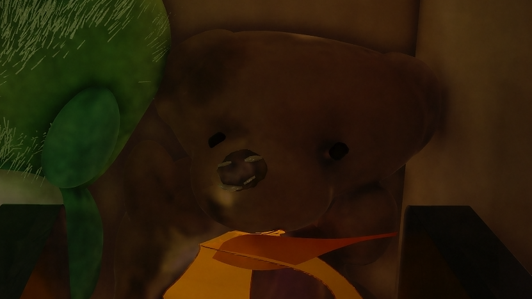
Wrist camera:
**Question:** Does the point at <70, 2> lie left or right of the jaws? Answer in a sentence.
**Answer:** For the point at <70, 2>, it's left.

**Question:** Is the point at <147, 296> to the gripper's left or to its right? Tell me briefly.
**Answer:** Should be left.

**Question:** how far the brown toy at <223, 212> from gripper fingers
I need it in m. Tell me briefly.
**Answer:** Something like 0.016 m.

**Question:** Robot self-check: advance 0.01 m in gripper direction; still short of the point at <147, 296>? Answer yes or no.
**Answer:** yes

